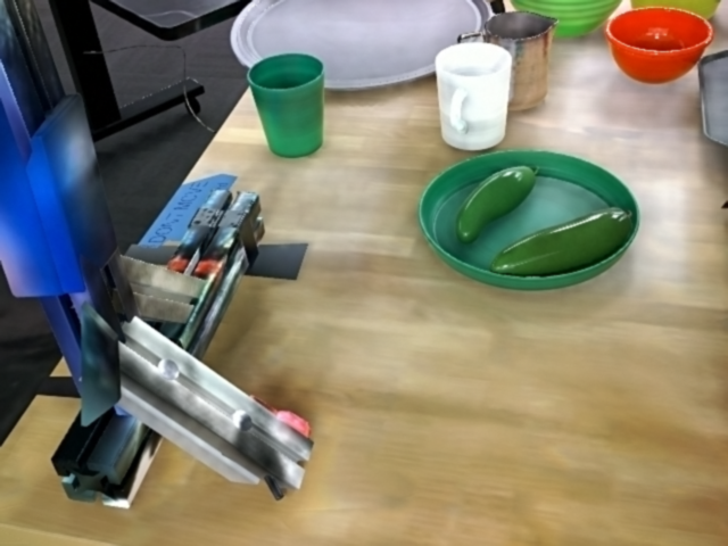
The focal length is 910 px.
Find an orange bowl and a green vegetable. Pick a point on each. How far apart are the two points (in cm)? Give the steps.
Orange bowl: pixel (654, 49), depth: about 100.8 cm
Green vegetable: pixel (479, 208), depth: about 78.1 cm
Difference across the image: about 29.4 cm
Depth difference = 100.8 - 78.1 = 22.7 cm
Distance = sqrt(difference across the image^2 + depth difference^2) = sqrt(29.4^2 + 22.7^2) = 37.1 cm
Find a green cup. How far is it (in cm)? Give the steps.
Location: (294, 99)
Edges: (285, 53), (285, 158)
Size in pixels = 158 - 53 = 105 px
Actual size: about 10.4 cm
Depth = focal length * actual size / size in pixels = 910 * 10.4 / 105 = 90.1 cm
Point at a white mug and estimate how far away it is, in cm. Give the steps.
Location: (482, 87)
Edges: (473, 42), (473, 149)
Size in pixels = 149 - 42 = 107 px
Actual size: about 10.6 cm
Depth = focal length * actual size / size in pixels = 910 * 10.6 / 107 = 90.1 cm
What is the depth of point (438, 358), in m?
0.685
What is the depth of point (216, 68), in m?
2.746
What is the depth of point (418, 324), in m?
0.715
